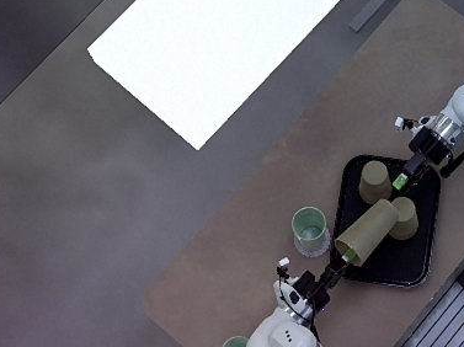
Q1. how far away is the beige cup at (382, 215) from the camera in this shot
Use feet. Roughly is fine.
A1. 10

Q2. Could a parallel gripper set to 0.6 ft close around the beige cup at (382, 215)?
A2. yes

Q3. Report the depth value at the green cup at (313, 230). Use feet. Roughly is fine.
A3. 11

